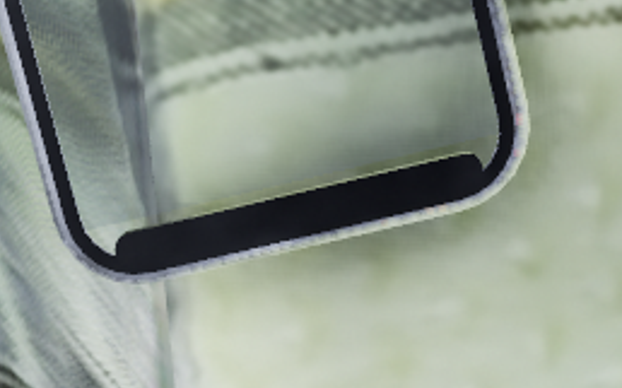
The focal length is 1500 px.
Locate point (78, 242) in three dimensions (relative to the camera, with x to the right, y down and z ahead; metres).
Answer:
(-0.025, 0.005, 0.160)

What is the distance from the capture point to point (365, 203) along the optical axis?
159mm

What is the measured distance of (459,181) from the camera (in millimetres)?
158

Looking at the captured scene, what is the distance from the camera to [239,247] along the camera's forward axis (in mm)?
160

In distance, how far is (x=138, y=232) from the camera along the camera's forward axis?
0.16 meters

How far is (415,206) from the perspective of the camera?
15.9 centimetres

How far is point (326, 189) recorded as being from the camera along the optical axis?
0.520 feet

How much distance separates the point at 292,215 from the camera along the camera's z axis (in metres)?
0.16

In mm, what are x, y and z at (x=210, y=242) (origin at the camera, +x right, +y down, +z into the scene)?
(-11, 5, 160)

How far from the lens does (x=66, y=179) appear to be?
0.16 metres

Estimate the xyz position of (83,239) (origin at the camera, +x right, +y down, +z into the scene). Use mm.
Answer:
(-24, 5, 160)

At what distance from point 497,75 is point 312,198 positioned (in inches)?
0.92

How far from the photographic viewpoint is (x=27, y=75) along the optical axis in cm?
15.6
